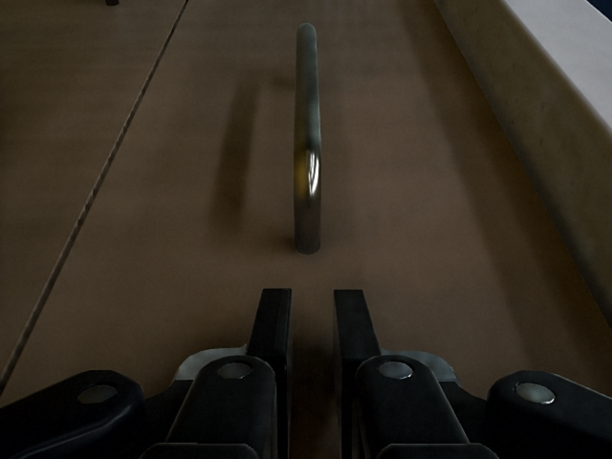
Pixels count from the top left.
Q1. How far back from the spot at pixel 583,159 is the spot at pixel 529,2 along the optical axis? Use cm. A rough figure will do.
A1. 6

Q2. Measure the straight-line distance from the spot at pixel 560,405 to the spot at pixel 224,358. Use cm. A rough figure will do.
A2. 5

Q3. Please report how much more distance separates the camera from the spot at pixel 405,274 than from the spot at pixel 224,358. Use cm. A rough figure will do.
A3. 7

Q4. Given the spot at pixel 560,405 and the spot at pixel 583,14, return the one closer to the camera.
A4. spot at pixel 560,405

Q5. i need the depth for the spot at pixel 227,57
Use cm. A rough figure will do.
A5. 24

